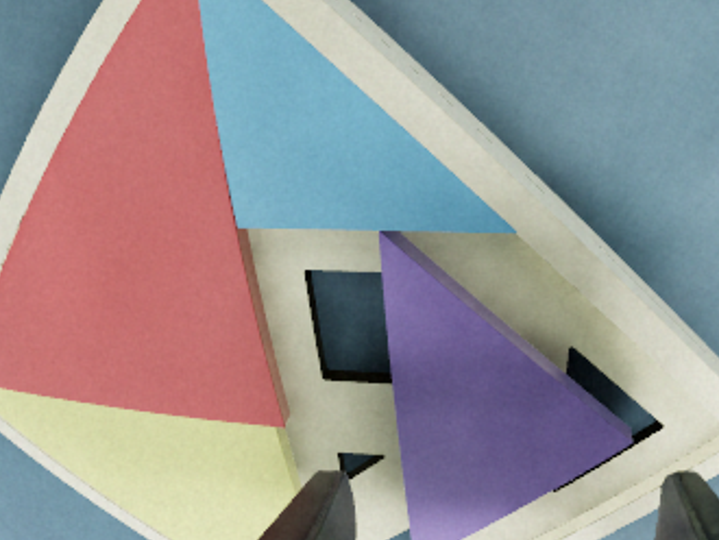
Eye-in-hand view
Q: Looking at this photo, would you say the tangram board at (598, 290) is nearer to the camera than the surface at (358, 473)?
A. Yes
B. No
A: A
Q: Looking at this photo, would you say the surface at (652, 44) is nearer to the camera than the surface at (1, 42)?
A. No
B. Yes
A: B
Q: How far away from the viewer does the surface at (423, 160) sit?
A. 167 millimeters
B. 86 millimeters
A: B
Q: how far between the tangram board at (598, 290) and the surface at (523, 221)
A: 16 millimeters
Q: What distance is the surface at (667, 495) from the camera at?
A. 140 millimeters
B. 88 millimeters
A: B
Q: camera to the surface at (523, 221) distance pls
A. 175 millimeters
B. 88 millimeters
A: B
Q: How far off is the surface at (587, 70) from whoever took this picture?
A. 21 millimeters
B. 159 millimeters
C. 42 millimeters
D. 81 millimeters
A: D
